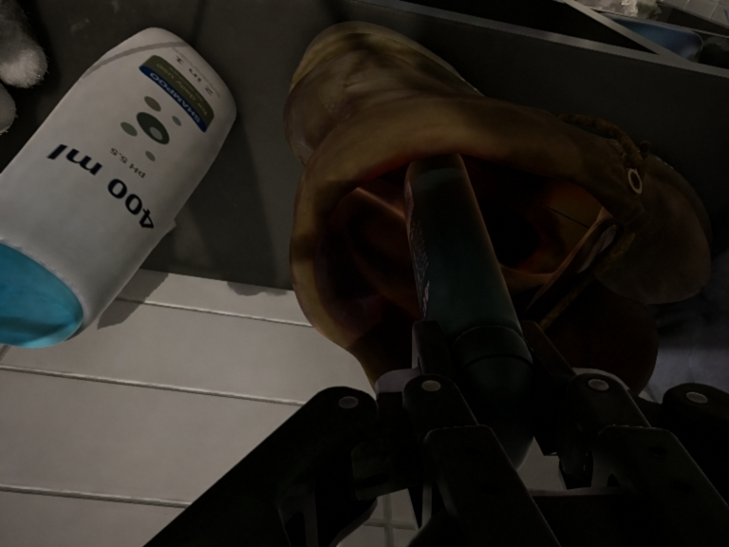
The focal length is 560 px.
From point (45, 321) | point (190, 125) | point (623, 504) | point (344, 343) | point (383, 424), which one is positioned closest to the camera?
point (623, 504)

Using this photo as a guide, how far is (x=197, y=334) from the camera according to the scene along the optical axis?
37.2cm

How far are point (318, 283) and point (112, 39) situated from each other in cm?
21.5

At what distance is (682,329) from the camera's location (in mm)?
399

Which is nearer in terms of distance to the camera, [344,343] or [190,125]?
[344,343]

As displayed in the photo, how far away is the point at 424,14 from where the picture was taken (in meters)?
0.319

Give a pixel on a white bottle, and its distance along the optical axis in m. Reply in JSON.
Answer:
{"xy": [157, 91], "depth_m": 0.262}

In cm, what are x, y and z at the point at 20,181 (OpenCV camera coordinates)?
(-11.0, -2.9, 17.8)

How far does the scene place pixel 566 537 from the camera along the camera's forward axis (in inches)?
3.28

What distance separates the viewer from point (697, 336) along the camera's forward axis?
39.0 centimetres

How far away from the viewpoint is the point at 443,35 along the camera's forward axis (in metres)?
0.325

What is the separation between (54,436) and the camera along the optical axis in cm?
29.0

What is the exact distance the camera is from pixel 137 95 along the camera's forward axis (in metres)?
0.248

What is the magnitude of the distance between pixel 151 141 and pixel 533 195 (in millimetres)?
224

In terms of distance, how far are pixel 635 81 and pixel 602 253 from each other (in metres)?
0.120

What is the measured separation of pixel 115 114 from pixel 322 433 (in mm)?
182

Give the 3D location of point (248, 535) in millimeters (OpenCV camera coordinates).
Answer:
(-17, 38, 81)

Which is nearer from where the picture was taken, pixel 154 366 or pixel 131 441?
pixel 131 441
